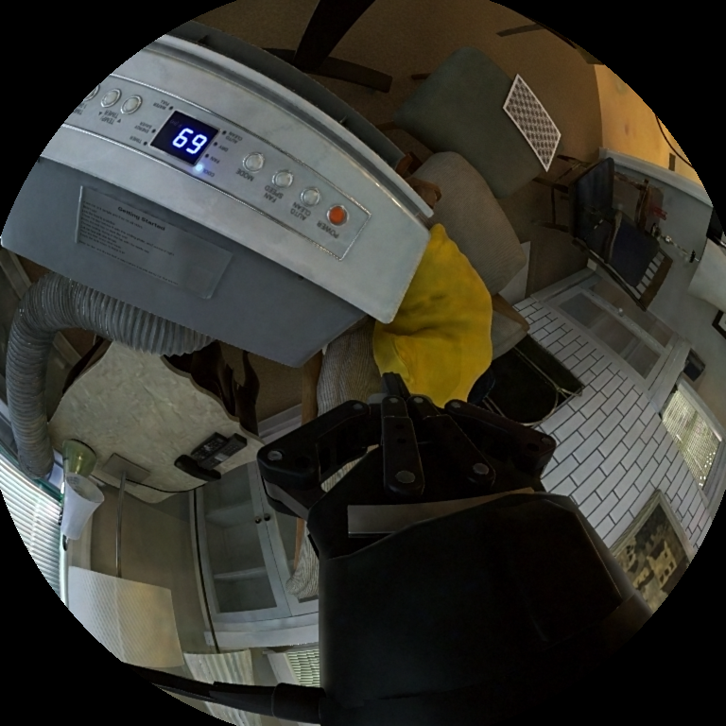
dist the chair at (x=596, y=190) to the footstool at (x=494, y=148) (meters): 0.811
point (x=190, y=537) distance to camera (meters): 1.025
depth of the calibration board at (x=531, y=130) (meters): 0.498
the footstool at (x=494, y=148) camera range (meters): 0.535
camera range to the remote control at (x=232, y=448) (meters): 0.647
